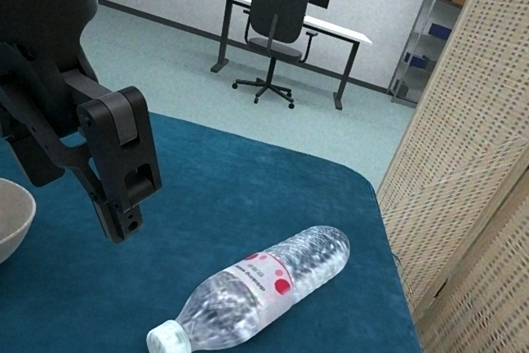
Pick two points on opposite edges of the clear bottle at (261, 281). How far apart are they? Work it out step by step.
True size: about 5.9 cm
Edges: (248, 257), (280, 315)
Size in the image = sqrt((280 - 248)^2 + (315 - 257)^2) = 66 px
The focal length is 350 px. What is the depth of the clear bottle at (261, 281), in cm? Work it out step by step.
Depth = focal length * true size / size in the image = 350 * 5.9 / 66 = 31.3 cm
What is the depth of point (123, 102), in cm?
14.6
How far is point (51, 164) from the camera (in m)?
0.240
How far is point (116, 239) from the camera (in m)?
0.215
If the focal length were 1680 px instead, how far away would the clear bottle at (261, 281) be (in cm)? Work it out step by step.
Depth = focal length * true size / size in the image = 1680 * 5.9 / 66 = 150.2 cm
